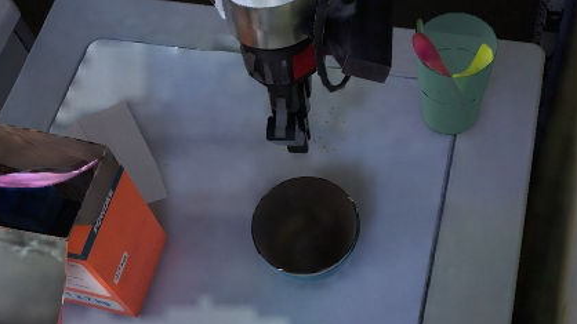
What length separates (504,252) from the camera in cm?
89.3

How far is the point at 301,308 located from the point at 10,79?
60.9 centimetres

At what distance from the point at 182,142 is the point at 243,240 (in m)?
0.162

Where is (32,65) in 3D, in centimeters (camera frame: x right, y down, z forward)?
(-35.7, -13.5, 111.5)

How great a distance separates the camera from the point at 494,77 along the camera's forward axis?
1005 mm

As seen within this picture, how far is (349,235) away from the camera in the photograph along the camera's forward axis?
89.4cm

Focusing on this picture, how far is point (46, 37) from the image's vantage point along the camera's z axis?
44.73 inches

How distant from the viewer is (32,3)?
2.443 meters

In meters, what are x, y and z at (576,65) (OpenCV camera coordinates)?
(0.410, -0.138, 1.152)

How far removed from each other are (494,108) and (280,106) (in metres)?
0.359

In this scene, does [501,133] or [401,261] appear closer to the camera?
[401,261]

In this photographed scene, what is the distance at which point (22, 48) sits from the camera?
1.222 meters

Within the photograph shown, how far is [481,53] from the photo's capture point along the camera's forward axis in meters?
0.851

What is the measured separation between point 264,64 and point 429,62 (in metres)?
0.253

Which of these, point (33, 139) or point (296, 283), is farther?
point (296, 283)

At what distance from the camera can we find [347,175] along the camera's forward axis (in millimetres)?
960

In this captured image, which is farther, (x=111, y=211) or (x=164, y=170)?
(x=164, y=170)
